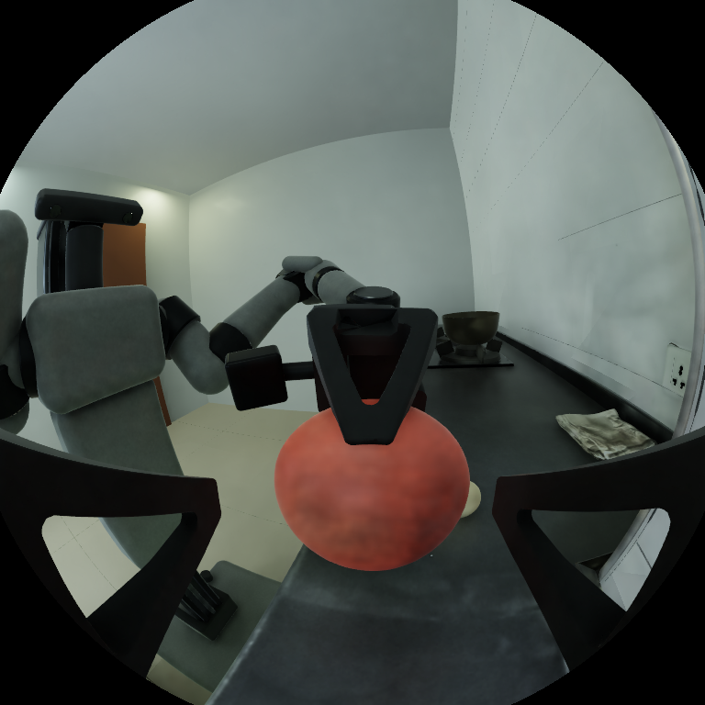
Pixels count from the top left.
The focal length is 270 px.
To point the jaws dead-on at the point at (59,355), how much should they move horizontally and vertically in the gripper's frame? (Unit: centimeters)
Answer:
The alignment correction needed for the point at (59,355) in the end effector's frame is 29.9 cm to the left and 5.0 cm up.
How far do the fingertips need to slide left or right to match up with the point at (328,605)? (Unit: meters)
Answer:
For the point at (328,605): 0.022 m to the left.
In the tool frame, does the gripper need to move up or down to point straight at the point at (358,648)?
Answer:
In the gripper frame, the vertical direction toward the point at (358,648) is down.
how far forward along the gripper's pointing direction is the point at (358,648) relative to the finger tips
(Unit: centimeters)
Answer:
Around 5.0 cm forward.
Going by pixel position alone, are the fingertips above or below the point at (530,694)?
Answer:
In the image, the fingertips are above the point at (530,694).
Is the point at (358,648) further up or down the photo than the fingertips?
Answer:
In the photo, the point at (358,648) appears further down.
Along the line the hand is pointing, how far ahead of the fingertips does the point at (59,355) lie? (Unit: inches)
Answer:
3.1 in forward.
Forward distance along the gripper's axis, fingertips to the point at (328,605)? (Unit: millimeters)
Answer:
Roughly 92 mm.
